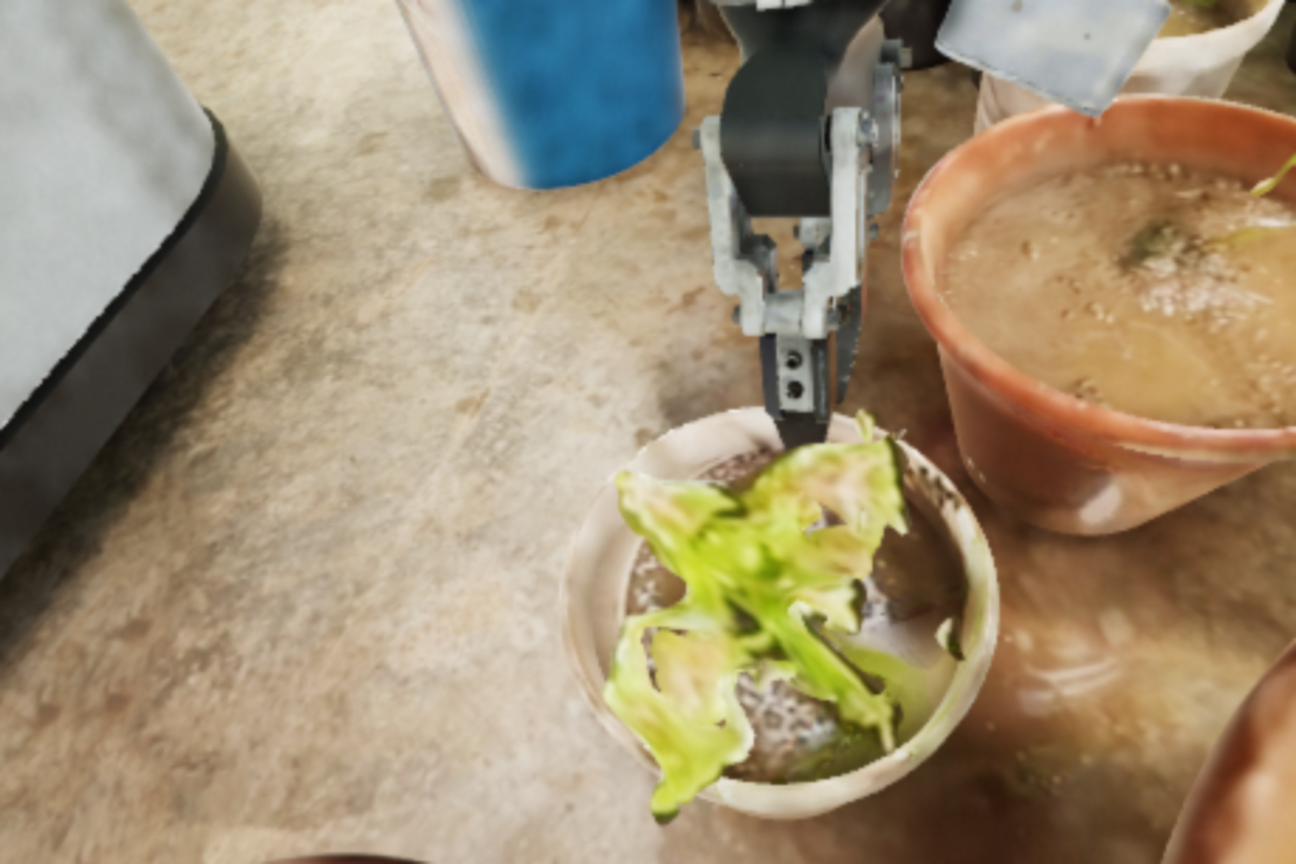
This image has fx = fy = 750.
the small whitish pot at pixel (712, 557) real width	0.136 metres
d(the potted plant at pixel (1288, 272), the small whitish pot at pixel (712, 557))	0.279 metres
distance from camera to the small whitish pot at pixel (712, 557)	0.193 metres
